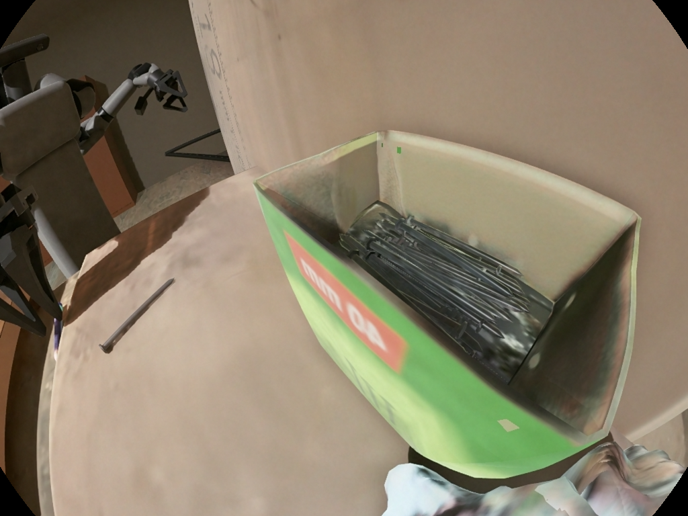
is the loose steel nail located at (x=118, y=332) nearer to camera compared to the green nail box located at (x=554, y=259)
Return JSON.
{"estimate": false}

farther from camera: the spot at pixel (x=107, y=326) or the spot at pixel (x=205, y=388)? Return JSON.
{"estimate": "spot at pixel (x=107, y=326)"}

Compare the depth of the spot at pixel (x=330, y=64) and the spot at pixel (x=91, y=232); which is closer to the camera? Return JSON.
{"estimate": "spot at pixel (x=330, y=64)"}

How far is the spot at pixel (x=330, y=64) to the loose steel nail located at (x=118, y=332) (m)? Return JSON.
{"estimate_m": 0.187}

For this photo, is the spot at pixel (x=158, y=387) or the spot at pixel (x=427, y=173) closer to the camera? Return JSON.
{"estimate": "spot at pixel (x=427, y=173)"}

At what distance from the camera does the spot at pixel (x=154, y=439) appear (m)? Return JSON.
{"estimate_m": 0.080}

Quick check: how far is the spot at pixel (x=91, y=232) from the green nail box located at (x=554, y=259) (m)? Return JSON.
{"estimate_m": 0.696}

how far is it the spot at pixel (x=107, y=326) to the spot at pixel (x=154, y=439)
Give it in m. Return JSON.
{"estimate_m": 0.098}

